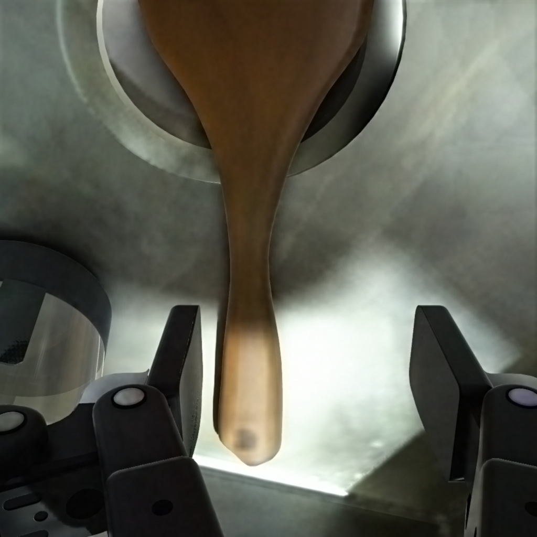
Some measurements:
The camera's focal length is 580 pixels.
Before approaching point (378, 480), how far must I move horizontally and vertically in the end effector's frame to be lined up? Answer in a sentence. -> The in-plane displacement from the gripper axis to point (378, 480) amounts to 63 mm right and 200 mm down.
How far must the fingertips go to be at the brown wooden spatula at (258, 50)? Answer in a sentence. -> From the end effector fingertips to the brown wooden spatula it is 88 mm.
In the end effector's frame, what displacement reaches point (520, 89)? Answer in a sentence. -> To touch point (520, 89), the robot must shift its gripper 74 mm right, 53 mm up and 73 mm forward.
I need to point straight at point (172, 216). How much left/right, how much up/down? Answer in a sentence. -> Depth aside, aligning with point (172, 216) needs a move of 47 mm left and 5 mm up.
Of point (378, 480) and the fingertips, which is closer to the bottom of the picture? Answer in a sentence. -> Point (378, 480) is closer to the bottom edge than the fingertips.
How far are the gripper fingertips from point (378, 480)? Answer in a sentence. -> The distance from the fingertips to point (378, 480) is 273 mm.
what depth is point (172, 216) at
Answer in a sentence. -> The estimated depth of point (172, 216) from the camera is 226 mm.
